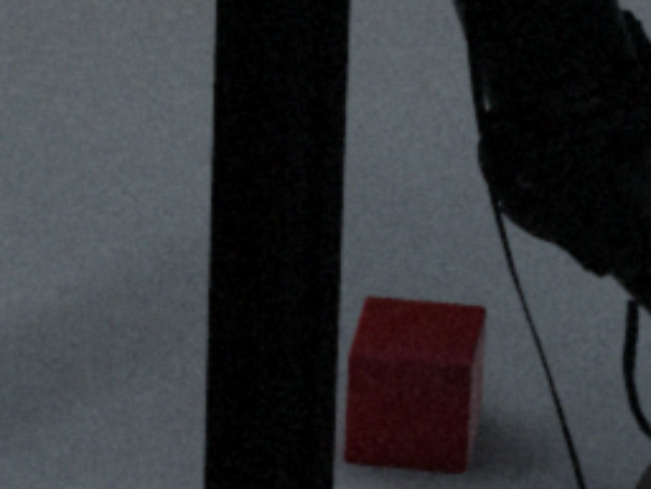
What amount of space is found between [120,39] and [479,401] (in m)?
0.372

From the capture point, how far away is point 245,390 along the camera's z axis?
215.0 centimetres

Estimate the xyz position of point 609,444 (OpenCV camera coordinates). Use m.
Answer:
(0.111, 0.078, 2.653)

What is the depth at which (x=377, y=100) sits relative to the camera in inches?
114.75

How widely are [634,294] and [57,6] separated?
584mm

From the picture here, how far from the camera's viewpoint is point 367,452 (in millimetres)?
2628

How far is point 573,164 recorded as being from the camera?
96.02 inches

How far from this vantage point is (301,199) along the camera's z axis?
210.9 cm

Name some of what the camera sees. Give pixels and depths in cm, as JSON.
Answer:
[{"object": "red cube", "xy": [392, 424], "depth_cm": 262.0}]

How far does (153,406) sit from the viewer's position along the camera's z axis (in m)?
2.669

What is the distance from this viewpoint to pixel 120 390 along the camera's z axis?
2679 millimetres

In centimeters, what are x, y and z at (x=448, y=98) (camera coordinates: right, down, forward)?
(5.3, -6.3, 291.9)

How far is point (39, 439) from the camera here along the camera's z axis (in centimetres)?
264.3
